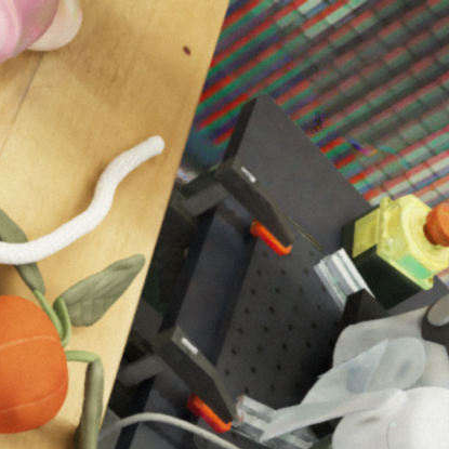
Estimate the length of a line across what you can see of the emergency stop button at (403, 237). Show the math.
True size ≈ 9.4 cm
Edges: (379, 201), (432, 279)
Apparent size = √((432 − 379)² + (279 − 201)²) = 94 px
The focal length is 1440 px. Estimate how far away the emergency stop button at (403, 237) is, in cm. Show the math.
Distance = focal length × true size ÷ apparent size = 1440 × 9.4 ÷ 94 = 144.0 cm
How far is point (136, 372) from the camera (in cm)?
118.7
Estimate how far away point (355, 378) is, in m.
1.15
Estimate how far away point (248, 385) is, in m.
1.24
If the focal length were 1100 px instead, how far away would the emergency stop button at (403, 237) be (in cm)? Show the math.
Distance = focal length × true size ÷ apparent size = 1100 × 9.4 ÷ 94 = 110.0 cm
